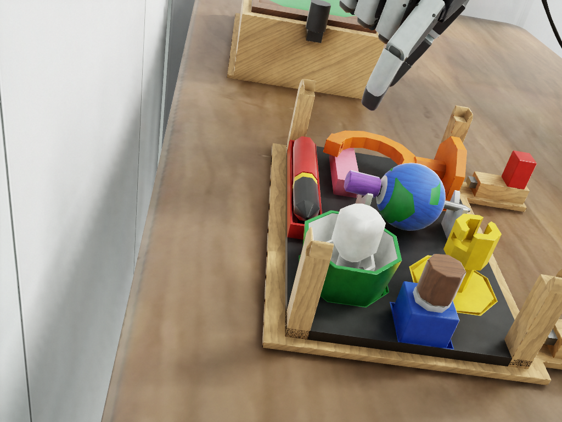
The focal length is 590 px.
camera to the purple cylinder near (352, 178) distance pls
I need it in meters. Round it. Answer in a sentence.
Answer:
That's 0.40 meters.
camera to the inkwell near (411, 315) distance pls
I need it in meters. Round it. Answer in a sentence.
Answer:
That's 0.32 meters.
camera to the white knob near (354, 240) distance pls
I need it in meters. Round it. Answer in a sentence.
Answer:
That's 0.34 meters.
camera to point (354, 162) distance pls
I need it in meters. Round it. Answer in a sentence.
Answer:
That's 0.47 meters.
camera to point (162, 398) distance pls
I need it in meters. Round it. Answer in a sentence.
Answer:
That's 0.29 meters.
